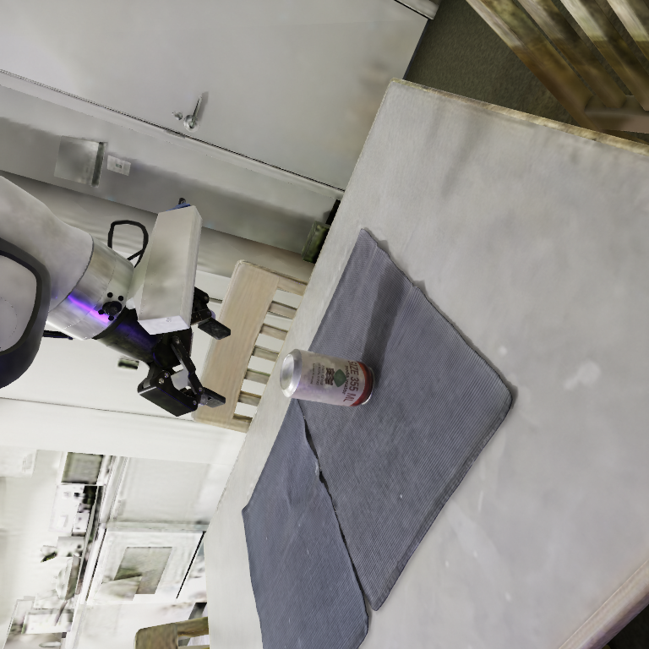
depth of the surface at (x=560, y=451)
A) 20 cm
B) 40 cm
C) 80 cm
B) 40 cm
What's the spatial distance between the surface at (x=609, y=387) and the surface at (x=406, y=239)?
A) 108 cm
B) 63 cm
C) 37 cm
C) 37 cm
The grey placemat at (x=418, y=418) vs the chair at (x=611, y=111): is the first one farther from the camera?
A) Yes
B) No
B) No
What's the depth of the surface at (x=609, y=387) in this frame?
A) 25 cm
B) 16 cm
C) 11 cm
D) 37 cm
D) 37 cm
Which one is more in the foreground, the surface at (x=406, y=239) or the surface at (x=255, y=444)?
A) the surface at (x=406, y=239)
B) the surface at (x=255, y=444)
A) the surface at (x=406, y=239)
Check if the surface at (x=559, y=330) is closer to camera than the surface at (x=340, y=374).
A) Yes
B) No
A) Yes
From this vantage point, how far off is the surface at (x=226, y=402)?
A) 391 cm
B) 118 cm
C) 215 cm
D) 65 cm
B) 118 cm
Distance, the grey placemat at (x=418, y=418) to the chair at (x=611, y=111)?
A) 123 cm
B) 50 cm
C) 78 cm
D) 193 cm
B) 50 cm
